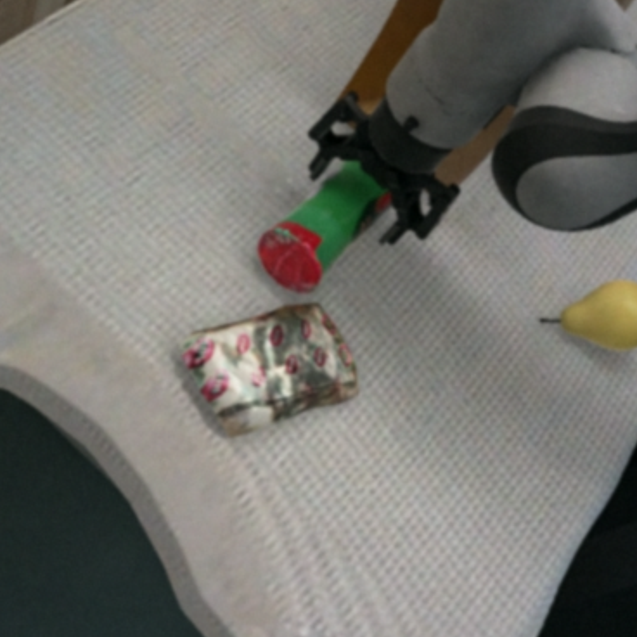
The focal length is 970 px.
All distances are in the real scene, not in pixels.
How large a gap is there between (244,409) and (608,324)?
41.2 centimetres

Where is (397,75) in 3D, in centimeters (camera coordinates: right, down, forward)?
(6.4, -19.7, 78.5)

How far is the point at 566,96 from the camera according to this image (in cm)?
67.6

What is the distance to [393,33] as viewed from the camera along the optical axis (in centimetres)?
93.6

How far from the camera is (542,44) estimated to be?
69.8 centimetres

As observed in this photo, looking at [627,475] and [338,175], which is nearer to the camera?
[338,175]

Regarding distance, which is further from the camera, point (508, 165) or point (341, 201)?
point (341, 201)

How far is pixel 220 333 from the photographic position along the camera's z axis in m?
0.828

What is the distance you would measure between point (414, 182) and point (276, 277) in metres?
0.157

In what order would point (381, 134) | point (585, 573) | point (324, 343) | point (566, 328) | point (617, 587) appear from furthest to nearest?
point (585, 573), point (617, 587), point (566, 328), point (324, 343), point (381, 134)

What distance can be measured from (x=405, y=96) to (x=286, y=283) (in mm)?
220

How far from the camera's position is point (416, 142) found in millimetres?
804

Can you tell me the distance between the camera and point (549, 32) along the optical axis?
68.8 centimetres

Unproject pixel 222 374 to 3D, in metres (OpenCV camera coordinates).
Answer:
(-0.081, 0.047, 0.810)

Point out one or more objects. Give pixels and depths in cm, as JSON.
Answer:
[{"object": "yellow fruit", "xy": [617, 317], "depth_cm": 99.6}, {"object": "green can", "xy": [305, 232], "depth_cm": 86.9}, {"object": "snack pack", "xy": [253, 383], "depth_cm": 82.2}]

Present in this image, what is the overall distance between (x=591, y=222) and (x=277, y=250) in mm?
300

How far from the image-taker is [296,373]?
2.775 ft

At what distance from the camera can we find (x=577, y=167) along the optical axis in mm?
656
